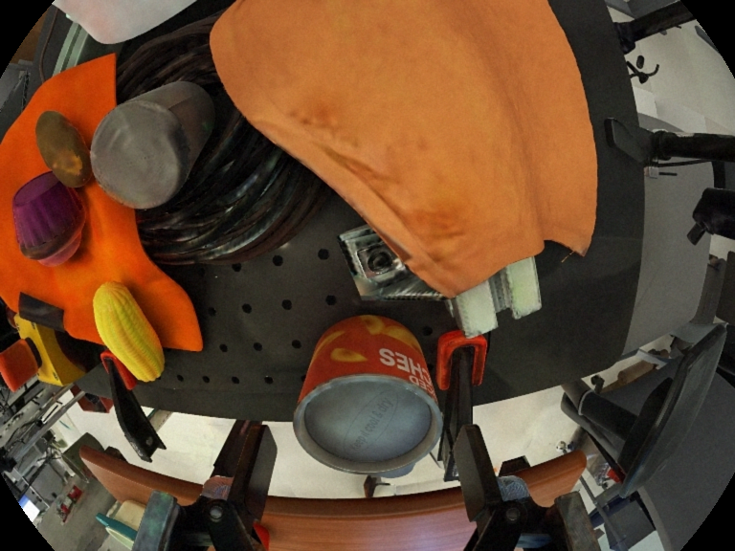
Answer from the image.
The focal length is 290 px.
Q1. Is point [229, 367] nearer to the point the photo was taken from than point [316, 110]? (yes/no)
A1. No.

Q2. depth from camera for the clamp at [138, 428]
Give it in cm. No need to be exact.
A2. About 17 cm.

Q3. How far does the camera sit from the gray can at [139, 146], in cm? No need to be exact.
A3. About 7 cm.

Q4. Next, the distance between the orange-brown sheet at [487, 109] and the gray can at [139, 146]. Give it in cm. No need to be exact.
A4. About 12 cm.

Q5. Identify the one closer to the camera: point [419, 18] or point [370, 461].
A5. Point [419, 18].

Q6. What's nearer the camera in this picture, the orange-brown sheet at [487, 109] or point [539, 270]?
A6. The orange-brown sheet at [487, 109].

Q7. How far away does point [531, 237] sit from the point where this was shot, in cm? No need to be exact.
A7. About 10 cm.

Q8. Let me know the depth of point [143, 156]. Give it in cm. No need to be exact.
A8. About 7 cm.

